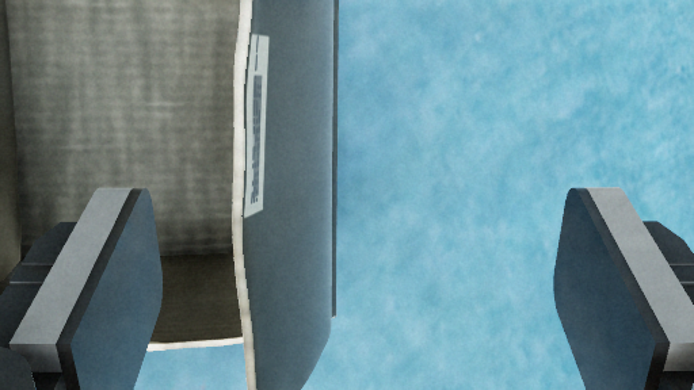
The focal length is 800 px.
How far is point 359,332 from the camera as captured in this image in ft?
1.074

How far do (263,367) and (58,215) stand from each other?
16.9 centimetres

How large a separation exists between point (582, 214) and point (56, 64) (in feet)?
0.737

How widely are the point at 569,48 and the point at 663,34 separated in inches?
1.69

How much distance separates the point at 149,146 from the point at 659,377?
0.236 metres

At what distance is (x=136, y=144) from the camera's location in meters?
0.294

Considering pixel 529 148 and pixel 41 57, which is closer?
pixel 41 57

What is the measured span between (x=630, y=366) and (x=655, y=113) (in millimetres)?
272

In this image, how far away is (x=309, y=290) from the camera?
0.183 m

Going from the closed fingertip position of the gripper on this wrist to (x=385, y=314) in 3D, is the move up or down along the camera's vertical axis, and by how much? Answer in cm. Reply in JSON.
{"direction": "down", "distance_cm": 4.2}

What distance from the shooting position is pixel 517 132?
0.329 metres

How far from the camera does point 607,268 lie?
10.2cm

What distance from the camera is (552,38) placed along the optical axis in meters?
0.326

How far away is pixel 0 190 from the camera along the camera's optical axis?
256mm

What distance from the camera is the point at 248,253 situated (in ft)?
0.477

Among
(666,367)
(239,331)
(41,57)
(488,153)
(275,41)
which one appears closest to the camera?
(666,367)

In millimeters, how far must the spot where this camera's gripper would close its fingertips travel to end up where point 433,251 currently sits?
210

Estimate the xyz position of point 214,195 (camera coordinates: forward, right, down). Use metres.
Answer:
(0.303, -0.050, 0.000)

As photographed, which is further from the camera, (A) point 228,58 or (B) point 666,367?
(A) point 228,58

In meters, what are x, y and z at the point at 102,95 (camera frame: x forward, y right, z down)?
(0.289, -0.088, -0.036)

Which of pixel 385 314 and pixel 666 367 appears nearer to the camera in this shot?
pixel 666 367

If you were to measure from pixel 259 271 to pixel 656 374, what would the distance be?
0.262 ft

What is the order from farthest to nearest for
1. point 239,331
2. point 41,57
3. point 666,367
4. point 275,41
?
point 41,57 > point 239,331 > point 275,41 > point 666,367

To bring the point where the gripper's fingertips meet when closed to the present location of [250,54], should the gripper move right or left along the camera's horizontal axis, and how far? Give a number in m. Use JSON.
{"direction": "left", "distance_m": 0.019}

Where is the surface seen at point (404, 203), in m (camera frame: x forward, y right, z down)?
(0.323, 0.023, 0.004)

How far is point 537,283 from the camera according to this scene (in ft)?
1.120

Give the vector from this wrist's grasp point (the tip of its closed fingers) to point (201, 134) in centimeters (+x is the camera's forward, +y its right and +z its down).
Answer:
(17.6, -5.6, -3.0)
